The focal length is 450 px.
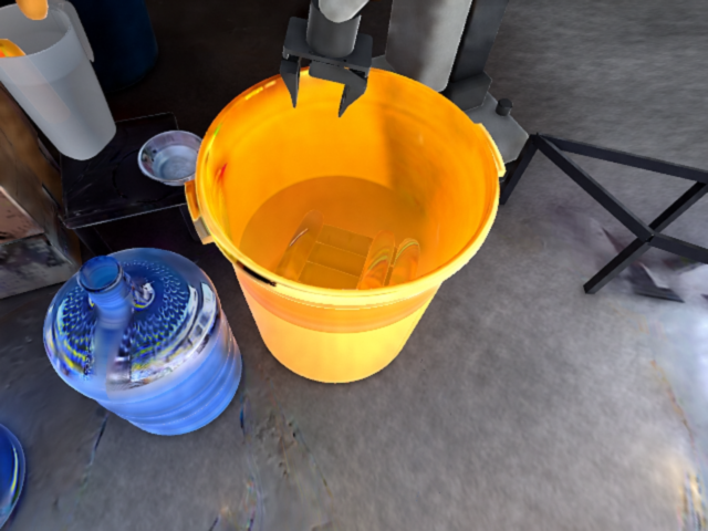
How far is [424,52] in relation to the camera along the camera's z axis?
0.97 meters

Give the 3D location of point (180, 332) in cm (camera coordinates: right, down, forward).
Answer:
(-25.9, 10.0, 67.4)

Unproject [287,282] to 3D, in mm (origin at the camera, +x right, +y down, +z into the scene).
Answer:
(-82, 21, 553)

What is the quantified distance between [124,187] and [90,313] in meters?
0.46

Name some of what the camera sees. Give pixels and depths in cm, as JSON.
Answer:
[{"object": "blue water jug", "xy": [178, 375], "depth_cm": 67.8}, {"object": "black metal stand", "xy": [678, 246], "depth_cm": 94.5}, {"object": "orange elongated bar", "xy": [384, 239], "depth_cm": 97.2}]

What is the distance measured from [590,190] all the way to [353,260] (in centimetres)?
55.9

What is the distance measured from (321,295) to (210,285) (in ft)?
0.92

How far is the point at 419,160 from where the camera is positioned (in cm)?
85.3

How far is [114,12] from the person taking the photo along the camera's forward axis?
123.7 centimetres

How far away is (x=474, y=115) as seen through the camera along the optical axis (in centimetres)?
120.0

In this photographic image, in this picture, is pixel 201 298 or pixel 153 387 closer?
pixel 153 387

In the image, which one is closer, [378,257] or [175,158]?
[378,257]

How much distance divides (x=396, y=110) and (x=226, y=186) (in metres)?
0.33

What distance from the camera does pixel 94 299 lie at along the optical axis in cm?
61.6

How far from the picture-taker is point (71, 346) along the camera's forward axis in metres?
0.65

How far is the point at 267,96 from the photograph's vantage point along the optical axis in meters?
0.75

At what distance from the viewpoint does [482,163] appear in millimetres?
693

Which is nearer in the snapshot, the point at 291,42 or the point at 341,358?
the point at 291,42
